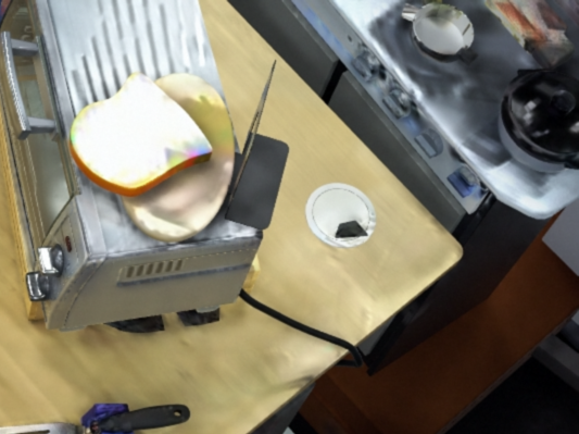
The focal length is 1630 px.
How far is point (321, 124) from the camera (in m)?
2.163
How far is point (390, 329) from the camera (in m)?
2.616
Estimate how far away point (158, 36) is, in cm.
188.3
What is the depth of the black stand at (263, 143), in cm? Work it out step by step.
Physical size ~ 4.9 cm
Endpoints: (246, 139), (288, 150)
Apparent size = sqrt((288 - 246)**2 + (150 - 139)**2) = 43 px
Depth = focal length * physical size / apparent size = 1630 * 4.9 / 43 = 185.7 cm
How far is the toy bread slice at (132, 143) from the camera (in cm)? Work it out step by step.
Physical size ~ 13.4 cm
Endpoints: (86, 176), (182, 108)
Apparent size = sqrt((182 - 86)**2 + (176 - 108)**2) = 118 px
Depth = focal length * physical size / apparent size = 1630 * 13.4 / 118 = 185.1 cm
